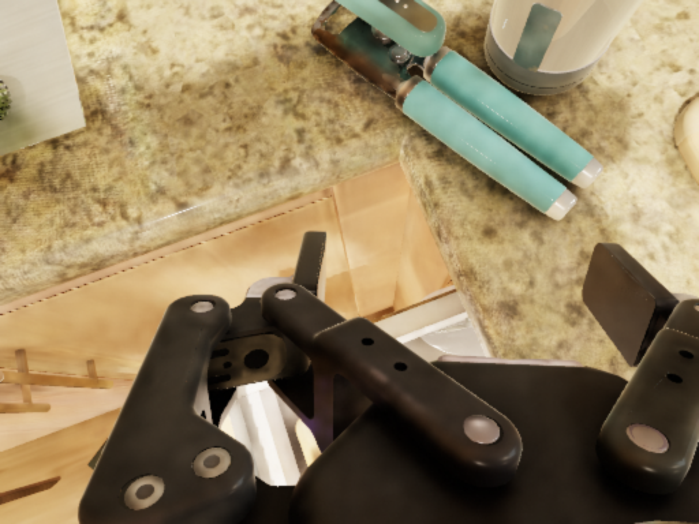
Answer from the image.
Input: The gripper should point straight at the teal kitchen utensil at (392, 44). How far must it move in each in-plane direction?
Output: 1cm to the left / 5cm up.
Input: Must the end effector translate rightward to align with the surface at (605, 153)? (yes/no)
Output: Yes.
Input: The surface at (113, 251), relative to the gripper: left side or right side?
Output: Left.
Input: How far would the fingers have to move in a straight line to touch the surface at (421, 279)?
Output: 43cm.
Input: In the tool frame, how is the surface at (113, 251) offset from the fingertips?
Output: 20cm to the left / 7cm down / 12cm forward.
